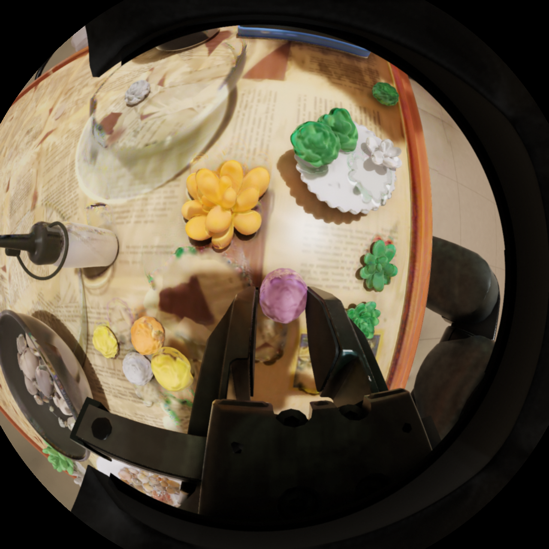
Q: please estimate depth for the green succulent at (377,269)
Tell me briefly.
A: 12.9cm or so.
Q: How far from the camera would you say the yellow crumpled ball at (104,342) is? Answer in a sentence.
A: It's 12.3cm away.
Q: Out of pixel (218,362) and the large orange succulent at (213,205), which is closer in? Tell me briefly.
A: pixel (218,362)
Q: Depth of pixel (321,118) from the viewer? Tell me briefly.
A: Depth: 10.3cm.
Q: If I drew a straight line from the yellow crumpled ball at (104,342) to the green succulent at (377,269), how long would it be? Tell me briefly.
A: About 20.4cm apart.
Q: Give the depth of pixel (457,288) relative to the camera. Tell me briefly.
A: 19.1cm, roughly.
